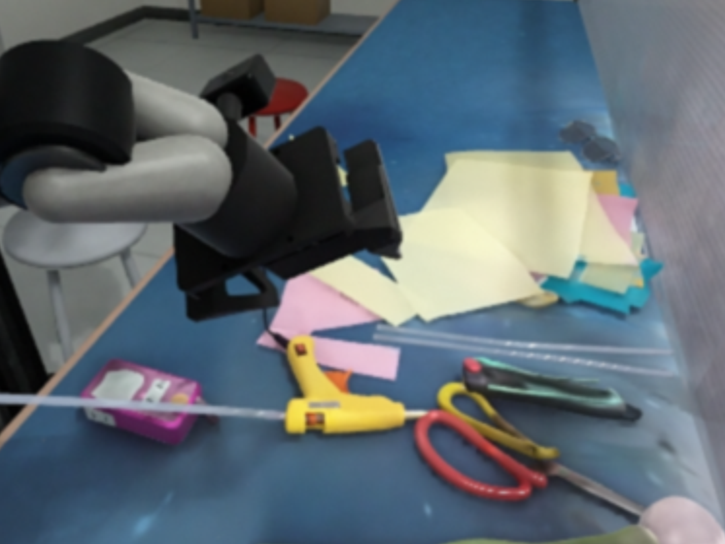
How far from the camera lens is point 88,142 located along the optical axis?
0.672 ft

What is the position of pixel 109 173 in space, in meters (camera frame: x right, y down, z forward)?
(-0.099, -0.038, 0.216)

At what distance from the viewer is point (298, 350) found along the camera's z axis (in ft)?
1.856

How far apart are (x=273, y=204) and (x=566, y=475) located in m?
0.362

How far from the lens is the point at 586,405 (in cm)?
54.8

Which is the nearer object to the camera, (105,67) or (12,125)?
(12,125)

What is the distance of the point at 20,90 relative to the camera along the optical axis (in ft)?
0.661

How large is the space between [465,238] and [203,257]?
510 millimetres

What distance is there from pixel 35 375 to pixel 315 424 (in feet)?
2.397

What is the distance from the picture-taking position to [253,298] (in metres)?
0.370

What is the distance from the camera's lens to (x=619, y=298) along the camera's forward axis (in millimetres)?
682

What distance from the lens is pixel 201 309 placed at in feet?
1.084

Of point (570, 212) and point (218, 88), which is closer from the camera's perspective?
point (218, 88)

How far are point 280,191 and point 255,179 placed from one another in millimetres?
20

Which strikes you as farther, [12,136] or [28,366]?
[28,366]

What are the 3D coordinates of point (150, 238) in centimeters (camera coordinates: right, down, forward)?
(-78.1, -12.7, 205.9)

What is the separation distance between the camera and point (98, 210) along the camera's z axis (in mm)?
217
